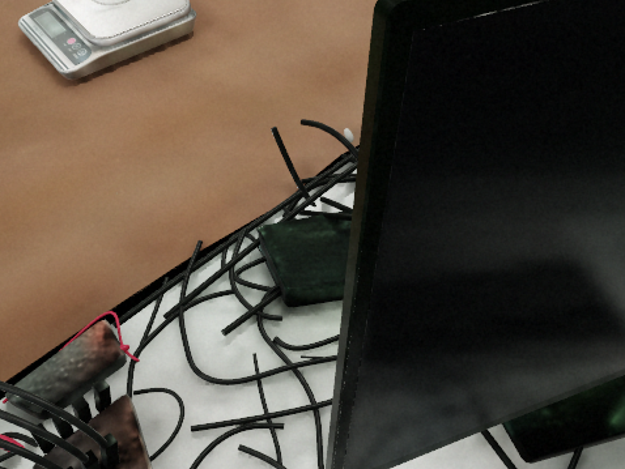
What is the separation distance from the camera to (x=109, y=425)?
46.3 cm

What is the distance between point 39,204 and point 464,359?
49.3cm

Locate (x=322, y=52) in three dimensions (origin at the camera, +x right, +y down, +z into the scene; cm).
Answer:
(1.2, -24.4, 81.5)

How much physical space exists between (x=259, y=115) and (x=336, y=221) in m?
0.206

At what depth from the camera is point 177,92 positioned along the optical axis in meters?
0.750

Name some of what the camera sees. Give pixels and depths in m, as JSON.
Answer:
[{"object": "digital scale", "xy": [94, 28], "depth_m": 0.753}]

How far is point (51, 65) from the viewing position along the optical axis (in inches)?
30.33

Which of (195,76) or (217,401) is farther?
(195,76)

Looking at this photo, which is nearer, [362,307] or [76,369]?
[362,307]

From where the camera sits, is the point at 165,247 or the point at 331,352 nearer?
the point at 331,352

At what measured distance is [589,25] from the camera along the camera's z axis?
18.2 cm

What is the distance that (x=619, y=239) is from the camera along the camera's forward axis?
0.288 meters

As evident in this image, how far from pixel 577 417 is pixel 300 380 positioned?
0.767 feet

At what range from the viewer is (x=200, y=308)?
56.3 centimetres

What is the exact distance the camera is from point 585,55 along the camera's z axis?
190 millimetres

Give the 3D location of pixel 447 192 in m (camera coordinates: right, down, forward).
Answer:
(0.047, -0.014, 0.210)

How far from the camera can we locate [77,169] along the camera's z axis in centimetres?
65.9
